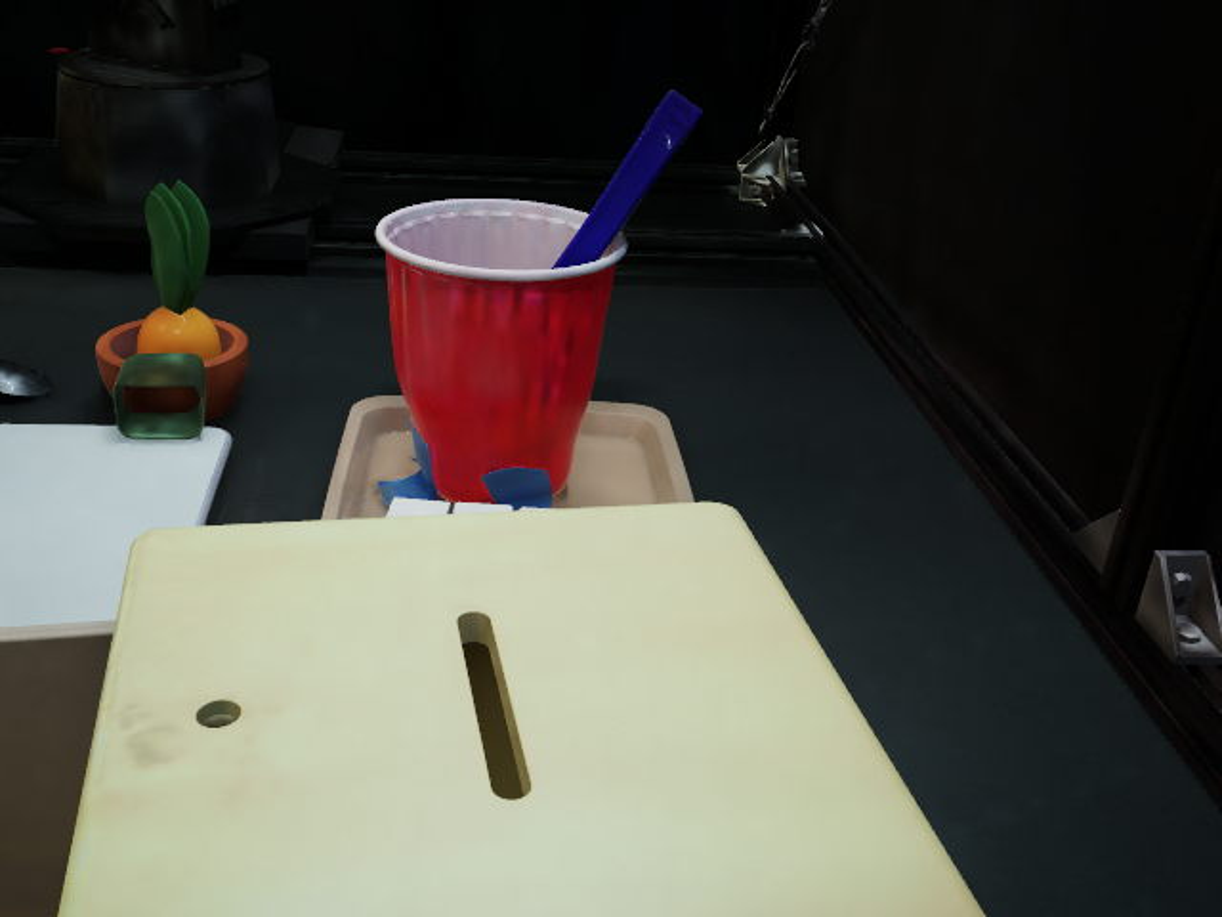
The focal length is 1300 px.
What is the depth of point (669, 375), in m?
0.691
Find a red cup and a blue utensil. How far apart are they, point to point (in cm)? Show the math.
Red cup: at (476, 281), depth ~ 47.5 cm
Blue utensil: at (652, 153), depth ~ 48.8 cm
Offset in the image plane ~ 8.2 cm
Depth offset = 48.8 - 47.5 = 1.3 cm
Straight-line distance = sqrt(offset in the image plane**2 + depth offset**2) = sqrt(8.2**2 + 1.3**2) = 8.3 cm
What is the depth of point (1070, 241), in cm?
56.5
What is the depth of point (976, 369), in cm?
67.1
